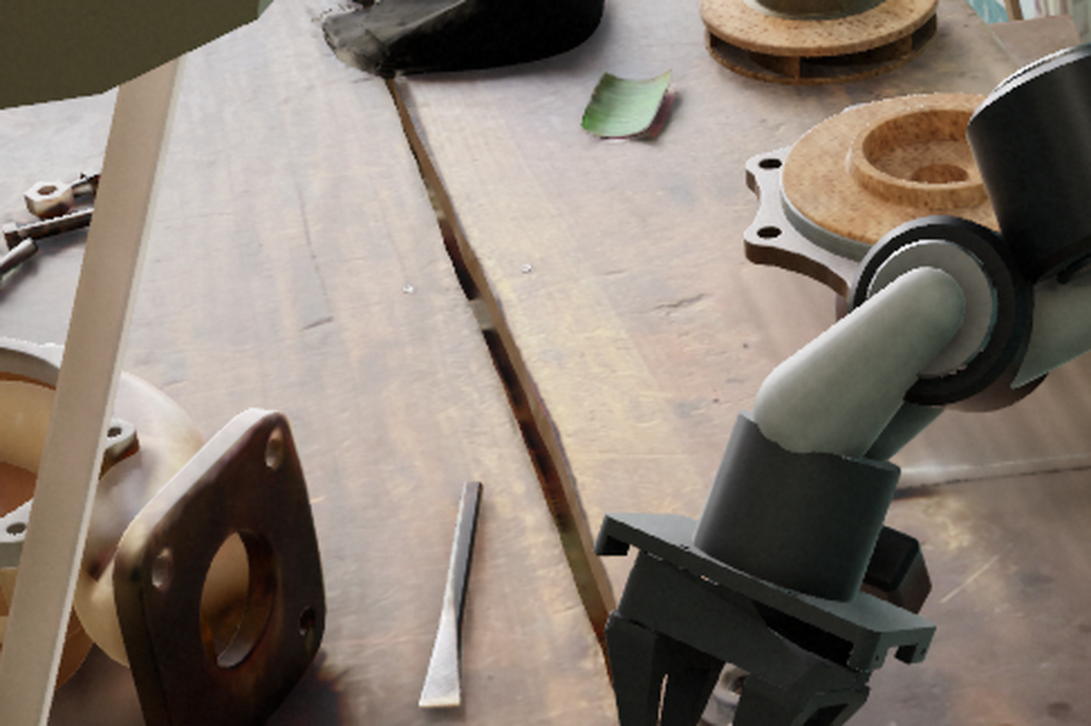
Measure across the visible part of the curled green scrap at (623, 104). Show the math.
True size ≈ 4.3 cm
Edges: (586, 104), (660, 104)
Size in pixels = 660 − 586 = 74 px
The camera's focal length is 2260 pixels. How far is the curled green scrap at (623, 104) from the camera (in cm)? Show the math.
Distance = focal length × true size / size in pixels = 2260 × 4.3 / 74 = 131.3 cm
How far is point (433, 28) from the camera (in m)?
1.342
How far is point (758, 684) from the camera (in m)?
0.708
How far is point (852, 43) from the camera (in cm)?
129.2
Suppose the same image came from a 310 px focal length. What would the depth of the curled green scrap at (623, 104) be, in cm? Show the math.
Distance = focal length × true size / size in pixels = 310 × 4.3 / 74 = 18.0 cm
